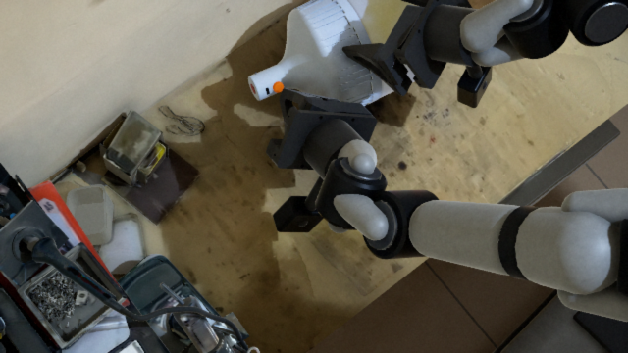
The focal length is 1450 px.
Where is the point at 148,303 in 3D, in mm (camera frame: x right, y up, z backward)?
(-170, -131, -1492)

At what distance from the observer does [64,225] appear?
1.407 metres

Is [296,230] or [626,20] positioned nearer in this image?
[626,20]

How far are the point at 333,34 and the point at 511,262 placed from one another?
1.300 feet

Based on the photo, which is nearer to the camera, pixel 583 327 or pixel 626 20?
pixel 626 20

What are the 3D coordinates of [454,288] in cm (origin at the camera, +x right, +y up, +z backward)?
(22.8, -18.2, -235.4)

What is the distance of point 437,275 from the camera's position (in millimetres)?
2358

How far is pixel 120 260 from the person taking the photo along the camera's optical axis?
1543mm

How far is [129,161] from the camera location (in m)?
1.525

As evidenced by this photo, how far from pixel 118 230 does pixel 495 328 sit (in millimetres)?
951

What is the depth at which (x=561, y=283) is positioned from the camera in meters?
1.186

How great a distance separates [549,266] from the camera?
118.4cm

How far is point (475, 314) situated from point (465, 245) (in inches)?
43.16

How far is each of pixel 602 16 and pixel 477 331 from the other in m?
1.059

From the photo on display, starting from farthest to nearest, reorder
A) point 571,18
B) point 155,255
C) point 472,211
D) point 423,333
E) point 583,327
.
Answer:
point 423,333
point 583,327
point 155,255
point 571,18
point 472,211

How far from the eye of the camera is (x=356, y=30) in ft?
4.996

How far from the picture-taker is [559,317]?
2162 mm
